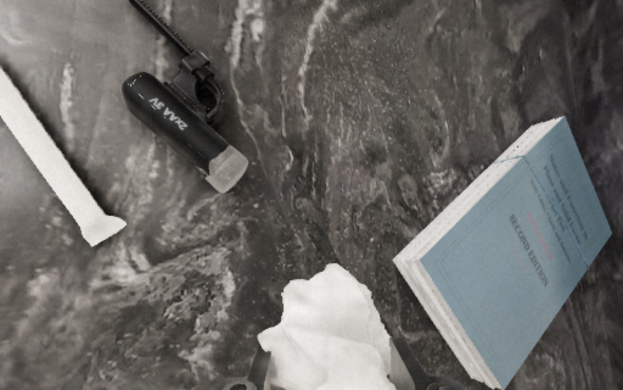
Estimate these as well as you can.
Lining up the fingers on the long white wrapped straw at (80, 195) means moving them 14.5cm to the left and 7.8cm up.
For a straight-on approach to the blue book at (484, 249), shift the end effector 14.5cm to the right and 3.3cm up.
Along the tool axis, the long white wrapped straw sits beyond the tool tip by 2.5cm.
